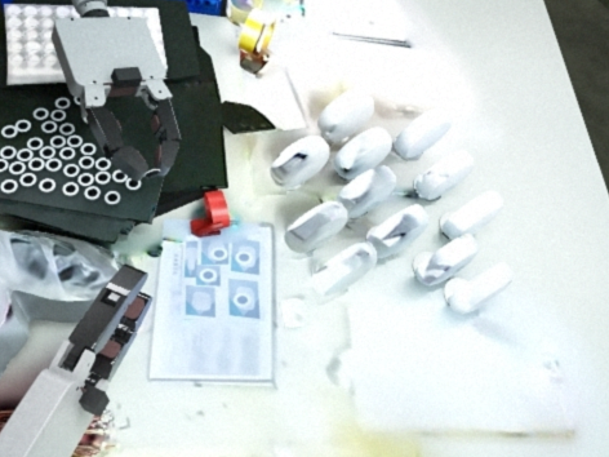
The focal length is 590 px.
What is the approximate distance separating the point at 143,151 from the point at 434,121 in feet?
1.933

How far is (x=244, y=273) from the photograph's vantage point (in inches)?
44.10

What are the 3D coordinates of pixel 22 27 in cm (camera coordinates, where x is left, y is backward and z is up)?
(55.5, -112.6, 39.5)

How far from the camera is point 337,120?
1.192 meters

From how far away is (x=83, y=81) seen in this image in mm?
898

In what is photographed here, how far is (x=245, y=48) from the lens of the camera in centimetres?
131.0

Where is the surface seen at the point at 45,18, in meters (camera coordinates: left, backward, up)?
(0.517, -1.142, 0.419)

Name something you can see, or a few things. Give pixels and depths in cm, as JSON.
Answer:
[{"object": "printed instruction sheet", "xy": [226, 287], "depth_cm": 110.0}, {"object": "glossy white disc", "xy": [287, 177], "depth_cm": 114.0}, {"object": "grey plastic bag", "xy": [21, 280], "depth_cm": 91.6}]

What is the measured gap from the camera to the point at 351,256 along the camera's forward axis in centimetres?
102.8

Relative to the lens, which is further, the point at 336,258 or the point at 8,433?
the point at 336,258

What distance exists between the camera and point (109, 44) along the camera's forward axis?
0.944m

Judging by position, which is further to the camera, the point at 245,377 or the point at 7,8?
the point at 7,8

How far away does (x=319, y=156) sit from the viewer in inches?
44.98

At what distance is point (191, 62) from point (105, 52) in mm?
305

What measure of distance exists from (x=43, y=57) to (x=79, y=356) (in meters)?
0.671

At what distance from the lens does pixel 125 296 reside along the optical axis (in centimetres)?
76.7

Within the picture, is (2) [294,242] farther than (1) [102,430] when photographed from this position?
Yes

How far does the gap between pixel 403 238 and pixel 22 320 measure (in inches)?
25.98
